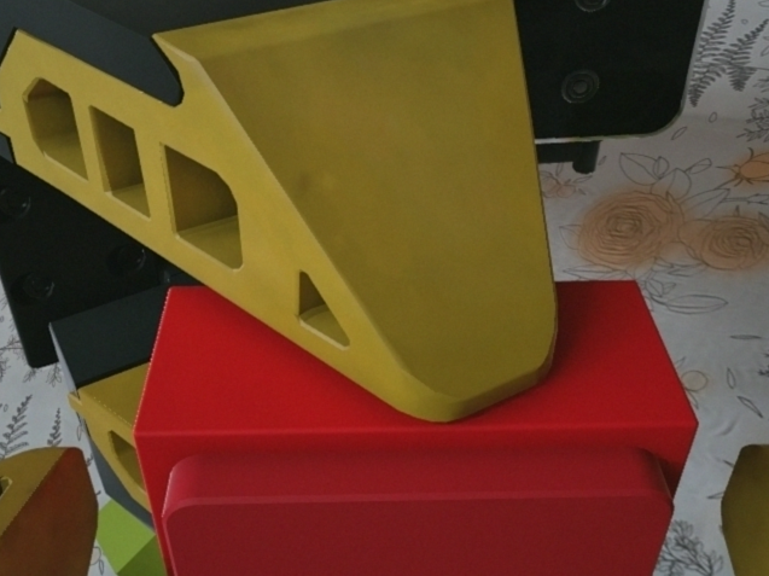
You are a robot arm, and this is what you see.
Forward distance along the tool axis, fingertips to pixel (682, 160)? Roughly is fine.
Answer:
10 in
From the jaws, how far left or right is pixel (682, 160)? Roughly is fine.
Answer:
5 in to the right
